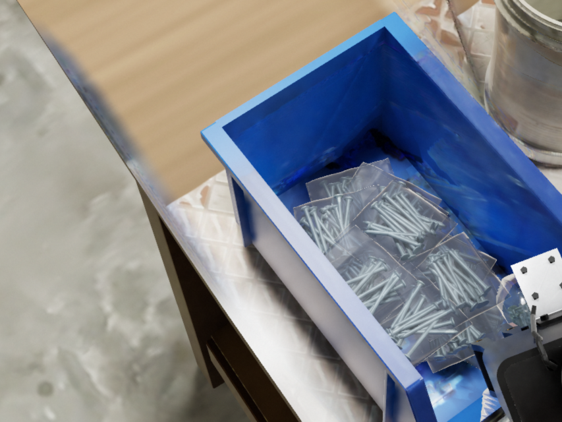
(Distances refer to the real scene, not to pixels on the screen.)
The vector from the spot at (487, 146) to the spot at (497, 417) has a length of 17 centimetres.
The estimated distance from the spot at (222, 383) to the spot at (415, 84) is 114 centimetres.
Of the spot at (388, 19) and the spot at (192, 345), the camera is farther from the spot at (192, 345).
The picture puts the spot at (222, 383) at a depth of 193 centimetres.
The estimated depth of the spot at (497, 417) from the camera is 80 centimetres.
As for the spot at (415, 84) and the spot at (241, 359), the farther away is the spot at (241, 359).
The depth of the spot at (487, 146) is 81 centimetres.
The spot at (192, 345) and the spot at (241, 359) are 14 centimetres apart.
